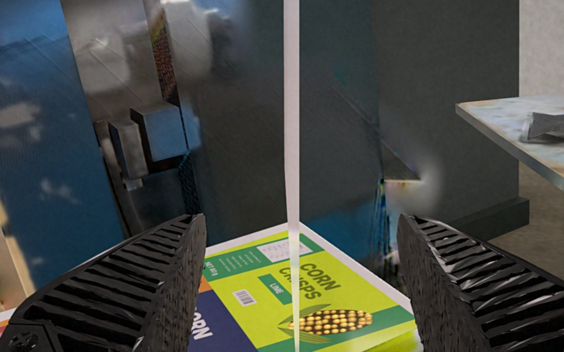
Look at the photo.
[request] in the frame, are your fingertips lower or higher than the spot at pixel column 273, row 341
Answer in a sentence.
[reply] The fingertips are higher in the frame.
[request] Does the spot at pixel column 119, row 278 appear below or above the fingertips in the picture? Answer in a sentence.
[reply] In the picture, the spot at pixel column 119, row 278 is below the fingertips.
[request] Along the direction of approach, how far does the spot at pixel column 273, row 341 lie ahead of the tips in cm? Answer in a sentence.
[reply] Looking down the gripper's axis, the fingertips are behind the spot at pixel column 273, row 341 by 26.2 centimeters.
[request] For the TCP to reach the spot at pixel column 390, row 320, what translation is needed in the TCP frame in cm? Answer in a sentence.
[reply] In gripper coordinates, the offset from the fingertips to the spot at pixel column 390, row 320 is 10.2 centimeters to the right, 31.3 centimeters down and 27.6 centimeters forward.
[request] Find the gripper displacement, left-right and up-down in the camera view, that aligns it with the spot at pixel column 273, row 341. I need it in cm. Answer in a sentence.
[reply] Aligning the claw with the spot at pixel column 273, row 341 in the gripper's own frame takes 1.4 centimeters to the left and 32.6 centimeters down.
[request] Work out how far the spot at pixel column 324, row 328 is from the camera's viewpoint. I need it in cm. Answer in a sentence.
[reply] The distance from the camera to the spot at pixel column 324, row 328 is 54.7 centimeters.
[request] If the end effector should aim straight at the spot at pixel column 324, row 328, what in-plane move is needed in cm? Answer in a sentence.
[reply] The horizontal and vertical correction to target the spot at pixel column 324, row 328 is 3.7 centimeters to the right and 32.1 centimeters down.
